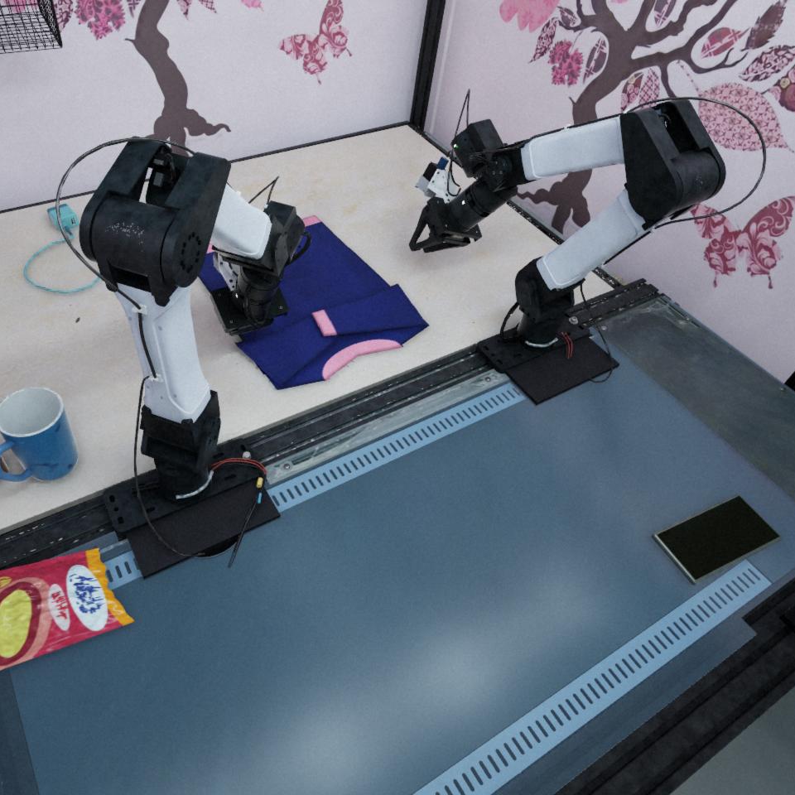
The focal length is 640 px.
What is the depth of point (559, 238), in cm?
131.0
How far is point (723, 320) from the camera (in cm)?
110.1
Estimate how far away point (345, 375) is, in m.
1.002
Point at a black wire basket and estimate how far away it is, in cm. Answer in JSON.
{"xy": [54, 23], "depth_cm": 96.3}
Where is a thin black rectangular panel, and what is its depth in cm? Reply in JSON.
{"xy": [724, 540], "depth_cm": 82.8}
